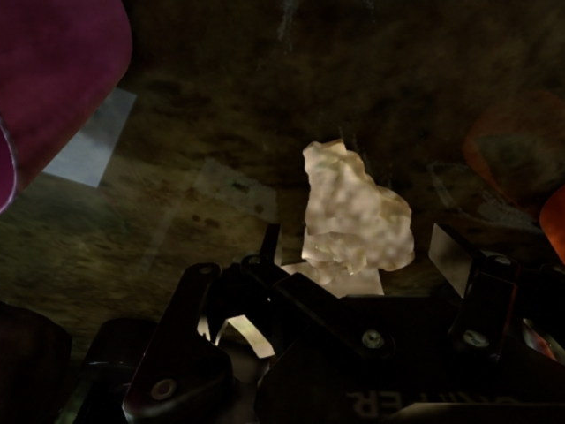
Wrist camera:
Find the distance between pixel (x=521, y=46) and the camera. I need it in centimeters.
11.4 centimetres
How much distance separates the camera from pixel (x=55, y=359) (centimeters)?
30.0 centimetres
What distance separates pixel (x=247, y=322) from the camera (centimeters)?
28.8 centimetres
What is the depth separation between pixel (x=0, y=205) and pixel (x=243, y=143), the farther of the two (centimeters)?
7.1 centimetres
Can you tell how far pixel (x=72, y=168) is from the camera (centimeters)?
17.1 centimetres
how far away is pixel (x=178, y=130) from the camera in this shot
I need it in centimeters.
15.1 centimetres
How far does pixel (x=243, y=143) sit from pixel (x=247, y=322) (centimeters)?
20.3 centimetres
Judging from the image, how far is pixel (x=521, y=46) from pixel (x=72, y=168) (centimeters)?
23.8 centimetres
